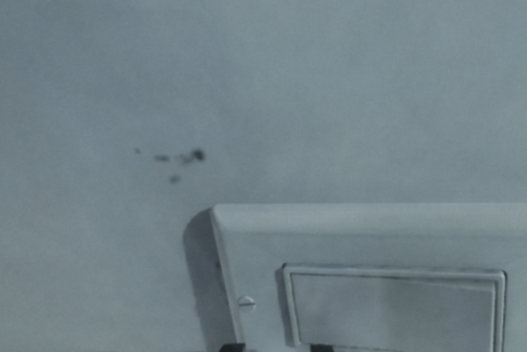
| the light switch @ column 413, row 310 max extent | 6.0 cm |
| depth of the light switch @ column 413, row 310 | 14.7 cm |
